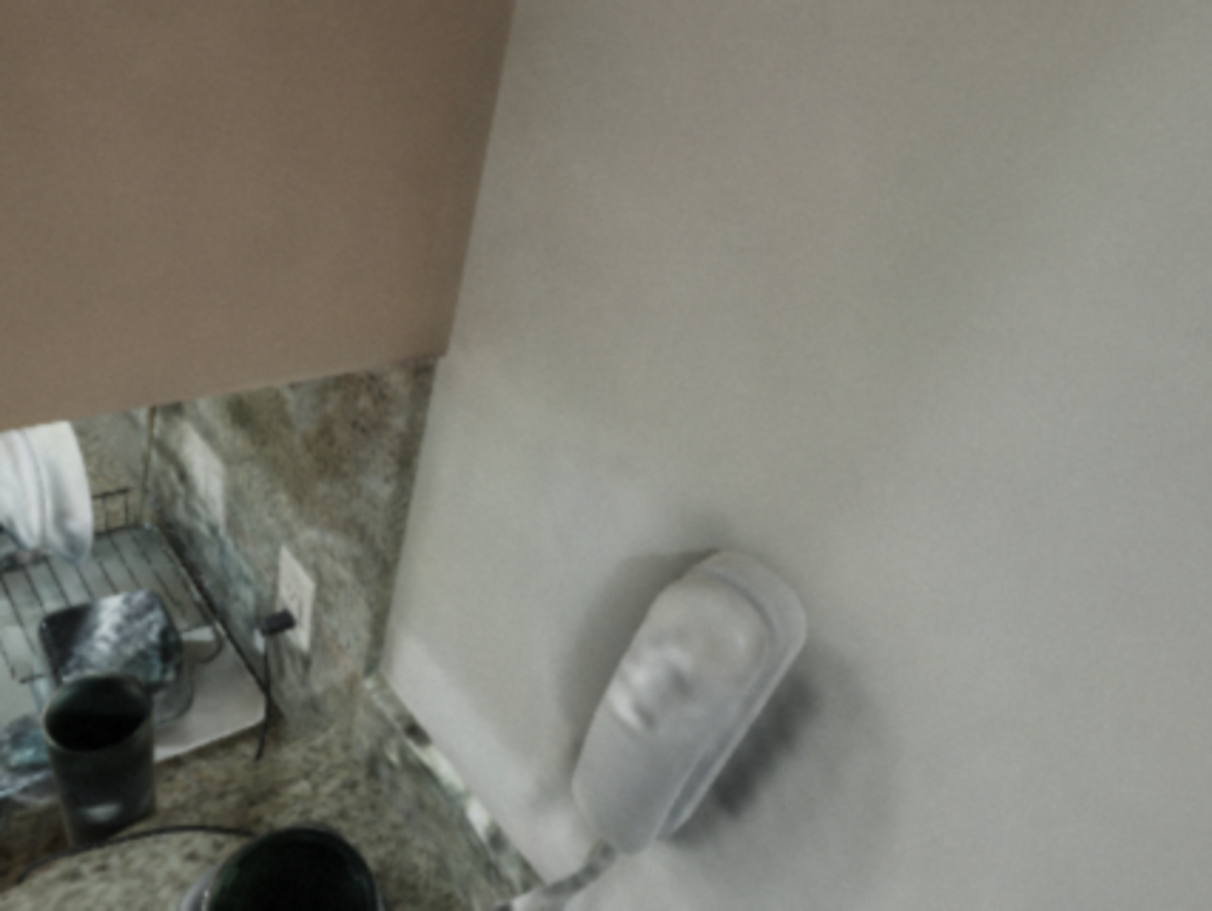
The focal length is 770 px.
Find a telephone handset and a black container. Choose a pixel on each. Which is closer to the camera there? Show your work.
Telephone handset: pixel (675, 701), depth ≈ 38.0 cm
Black container: pixel (112, 761), depth ≈ 64.8 cm
Compare the depths: 38.0 < 64.8
Closer: telephone handset
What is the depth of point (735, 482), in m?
0.40
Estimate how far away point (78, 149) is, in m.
0.33
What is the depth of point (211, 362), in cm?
43.5
